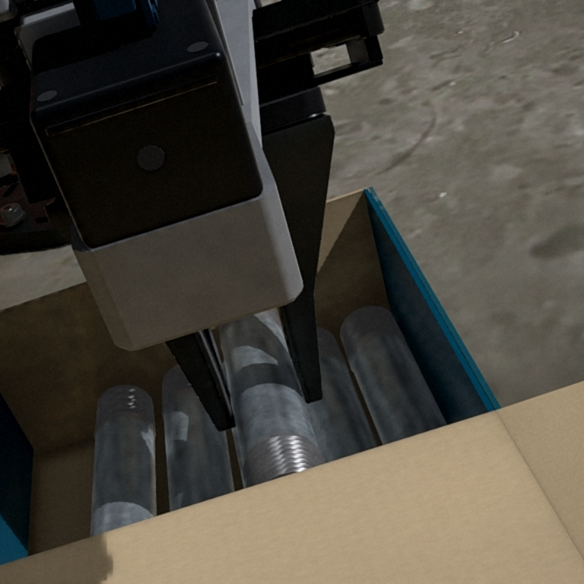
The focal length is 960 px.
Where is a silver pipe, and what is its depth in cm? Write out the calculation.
Position in the image: (403, 391)
Endpoints: (358, 385), (415, 361)
Span in pixels = sqrt((415 - 358)**2 + (385 - 361)**2) = 62 px
True span ~ 1.9 cm
Depth = focal length * true span / span in pixels = 960 * 1.9 / 62 = 29.4 cm
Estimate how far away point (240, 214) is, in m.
0.145
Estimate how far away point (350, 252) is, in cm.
30.4
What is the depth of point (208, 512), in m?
0.205
